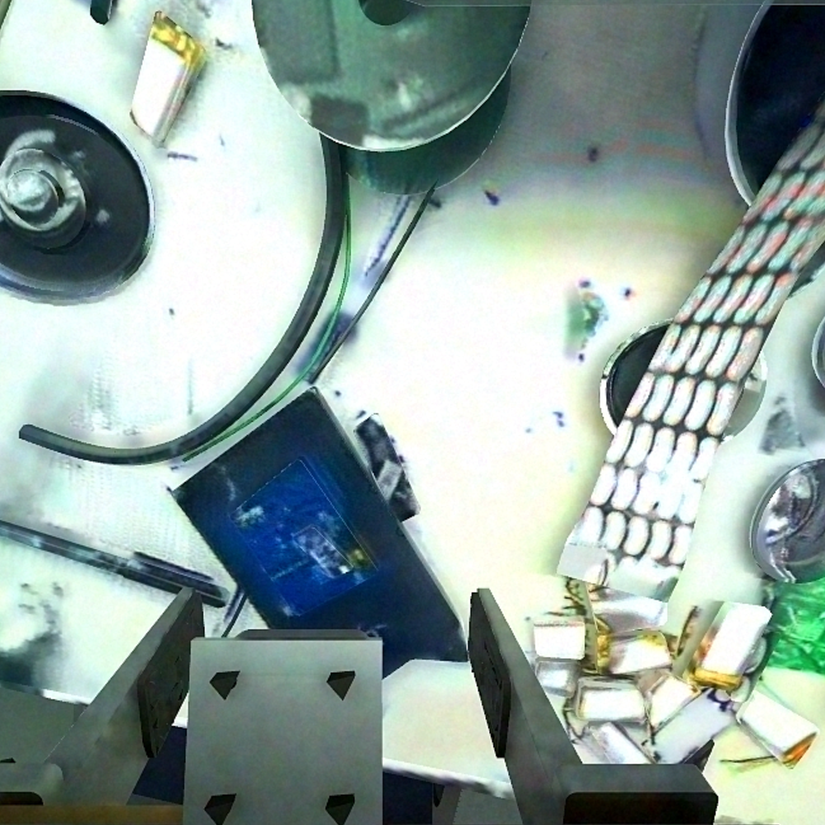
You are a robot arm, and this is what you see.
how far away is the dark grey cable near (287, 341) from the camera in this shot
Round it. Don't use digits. Nine inches
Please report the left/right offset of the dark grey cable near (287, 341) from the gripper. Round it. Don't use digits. Left: one inch
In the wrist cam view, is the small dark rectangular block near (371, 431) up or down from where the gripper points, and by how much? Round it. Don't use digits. Up: two inches
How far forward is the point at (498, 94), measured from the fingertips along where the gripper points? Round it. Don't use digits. Three inches
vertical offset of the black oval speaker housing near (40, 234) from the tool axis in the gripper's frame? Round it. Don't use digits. Up: five inches
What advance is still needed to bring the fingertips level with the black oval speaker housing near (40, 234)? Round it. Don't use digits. Four inches
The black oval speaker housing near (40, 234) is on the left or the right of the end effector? Left
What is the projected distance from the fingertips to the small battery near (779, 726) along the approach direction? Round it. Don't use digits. Two inches
